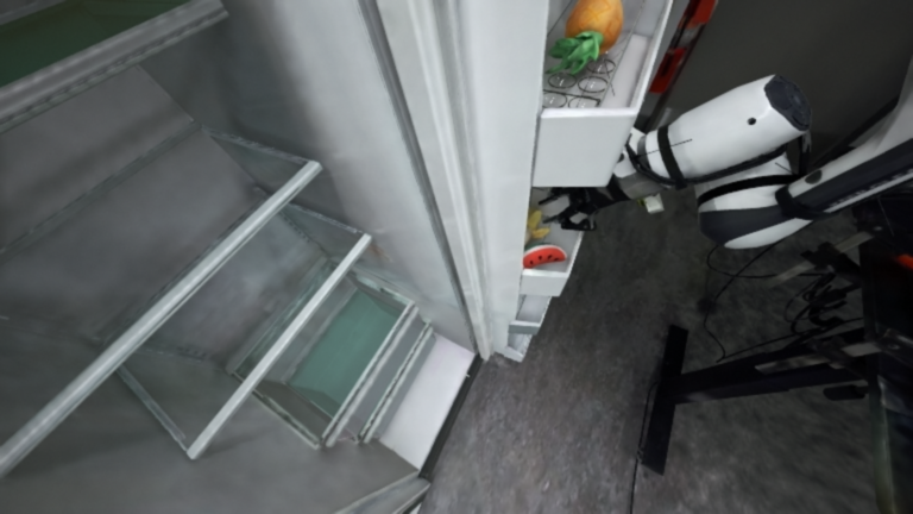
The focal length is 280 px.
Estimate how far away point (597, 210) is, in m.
0.490
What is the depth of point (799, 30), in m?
1.364
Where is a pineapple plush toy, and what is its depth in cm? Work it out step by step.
Position in the image: (583, 25)
Edge pixels: (566, 27), (609, 49)
Apparent size = √((609 - 566)² + (49 - 27)²) = 48 px
Physical size ≈ 7.4 cm
Distance = focal length · physical size / apparent size = 280 · 7.4 / 48 = 43.2 cm
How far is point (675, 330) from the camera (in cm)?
127.1
